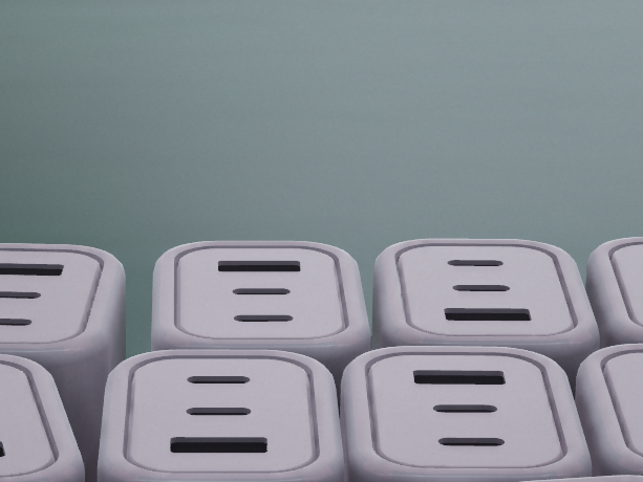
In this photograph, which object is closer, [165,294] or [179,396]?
[179,396]

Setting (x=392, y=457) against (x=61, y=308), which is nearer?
(x=392, y=457)

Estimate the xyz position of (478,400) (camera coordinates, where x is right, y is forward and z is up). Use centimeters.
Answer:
(2.0, 35.9, -2.0)

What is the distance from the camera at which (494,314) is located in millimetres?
391

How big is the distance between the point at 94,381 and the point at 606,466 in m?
0.073

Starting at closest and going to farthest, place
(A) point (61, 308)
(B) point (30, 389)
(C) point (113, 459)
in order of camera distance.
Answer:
(C) point (113, 459) < (B) point (30, 389) < (A) point (61, 308)

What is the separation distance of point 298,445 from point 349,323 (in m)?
0.043

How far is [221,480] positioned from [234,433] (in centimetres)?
1.5

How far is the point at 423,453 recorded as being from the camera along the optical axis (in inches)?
13.49

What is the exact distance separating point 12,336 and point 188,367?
0.026m

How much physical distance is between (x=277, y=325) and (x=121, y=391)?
0.105 ft

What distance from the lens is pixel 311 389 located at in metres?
0.364

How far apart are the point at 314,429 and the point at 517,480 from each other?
1.14 inches

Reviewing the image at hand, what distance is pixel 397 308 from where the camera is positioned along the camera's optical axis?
1.278 feet

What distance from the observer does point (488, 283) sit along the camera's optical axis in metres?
0.401

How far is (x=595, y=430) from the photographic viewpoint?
35.3 cm

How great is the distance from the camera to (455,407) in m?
0.358

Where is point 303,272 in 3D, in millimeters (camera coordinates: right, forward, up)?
(-3, 404, -4)

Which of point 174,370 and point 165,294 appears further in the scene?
point 165,294

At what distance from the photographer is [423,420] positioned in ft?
1.156

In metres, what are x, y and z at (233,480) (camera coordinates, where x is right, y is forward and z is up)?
(-0.010, 0.334, -0.028)

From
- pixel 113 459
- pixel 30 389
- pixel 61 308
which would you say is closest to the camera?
pixel 113 459

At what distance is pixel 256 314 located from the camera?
1.271ft
